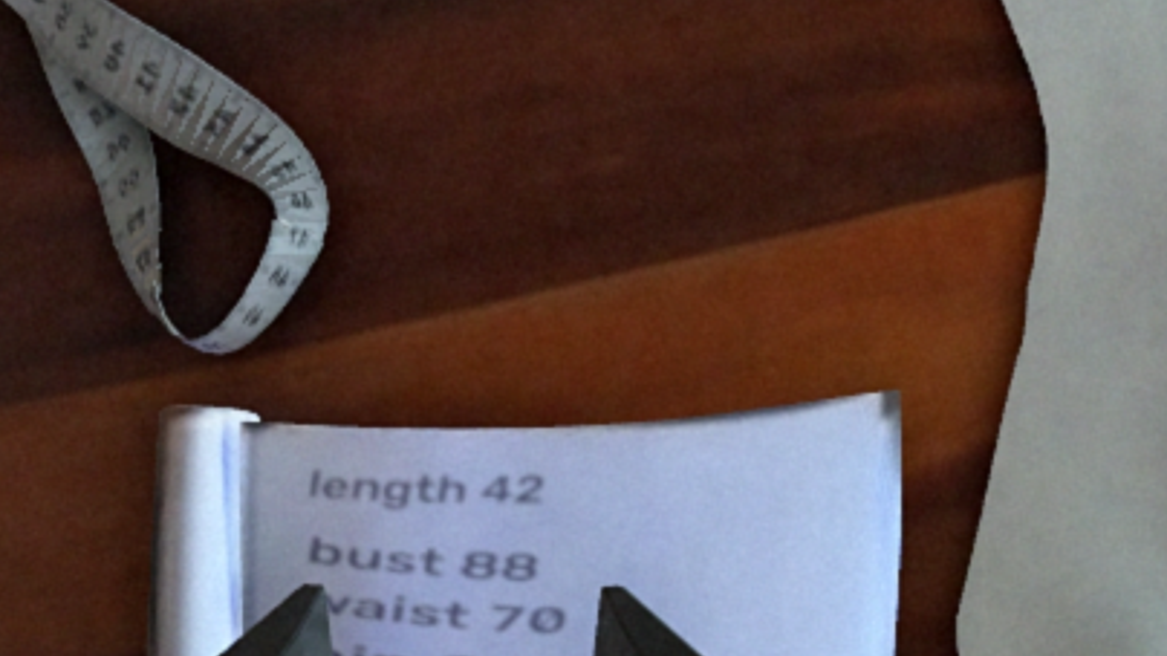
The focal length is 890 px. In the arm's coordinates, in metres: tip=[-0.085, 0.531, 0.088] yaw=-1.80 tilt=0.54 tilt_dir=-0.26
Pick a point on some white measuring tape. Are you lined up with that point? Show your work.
White measuring tape: at (90, 41)
Going straight down, the gripper lands at: (459, 579)
Gap right in the image ≈ -0.086 m
Gap up in the image ≈ 0.114 m
Image right, in the arm's axes = (cos(yaw), sin(yaw)) = (cos(-1.80), sin(-1.80)) = (-0.227, -0.974)
Image up, in the arm's axes = (-sin(yaw), cos(yaw)) = (0.974, -0.227)
Move = gap right × image right + gap up × image up = -0.086 × (-0.227, -0.974) + 0.114 × (0.974, -0.227) = (0.131, 0.058) m
New position = tip + move = (-0.085, 0.531) + (0.131, 0.058) = (0.046, 0.589) m
Length of the move = √(0.131² + 0.058²) = 0.143 m
Lined up (within 0.02 m)? 0.143 ≥ 0.02, so no
